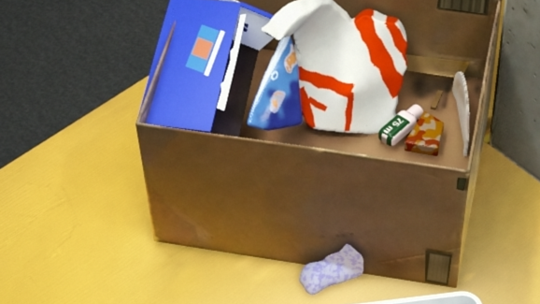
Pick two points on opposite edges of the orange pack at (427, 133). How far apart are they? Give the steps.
Physical span: about 4.7 cm
Edges: (412, 130), (441, 137)
Span in pixels = sqrt((441 - 412)^2 + (137 - 130)^2) = 30 px
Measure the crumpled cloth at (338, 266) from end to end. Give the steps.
Physical span: about 10.1 cm
Edges: (302, 285), (361, 255)
Span in pixels = sqrt((361 - 302)^2 + (285 - 255)^2) = 66 px
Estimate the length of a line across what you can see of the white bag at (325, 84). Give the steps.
Physical span: about 18.5 cm
Edges: (315, 128), (343, 9)
Span in pixels = sqrt((343 - 315)^2 + (128 - 9)^2) = 122 px
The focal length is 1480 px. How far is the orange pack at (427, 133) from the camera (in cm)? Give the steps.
Depth = focal length * physical span / span in pixels = 1480 * 4.7 / 30 = 231.9 cm
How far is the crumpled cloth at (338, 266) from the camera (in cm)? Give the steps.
Depth = focal length * physical span / span in pixels = 1480 * 10.1 / 66 = 226.5 cm
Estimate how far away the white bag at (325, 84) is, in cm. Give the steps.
Depth = focal length * physical span / span in pixels = 1480 * 18.5 / 122 = 224.4 cm
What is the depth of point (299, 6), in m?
2.124
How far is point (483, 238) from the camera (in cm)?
225.3
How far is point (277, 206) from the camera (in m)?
2.134
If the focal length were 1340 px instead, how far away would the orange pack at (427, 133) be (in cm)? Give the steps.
Depth = focal length * physical span / span in pixels = 1340 * 4.7 / 30 = 209.9 cm
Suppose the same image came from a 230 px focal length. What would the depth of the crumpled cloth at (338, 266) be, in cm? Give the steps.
Depth = focal length * physical span / span in pixels = 230 * 10.1 / 66 = 35.2 cm
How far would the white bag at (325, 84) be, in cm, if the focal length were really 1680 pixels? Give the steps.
Depth = focal length * physical span / span in pixels = 1680 * 18.5 / 122 = 254.8 cm
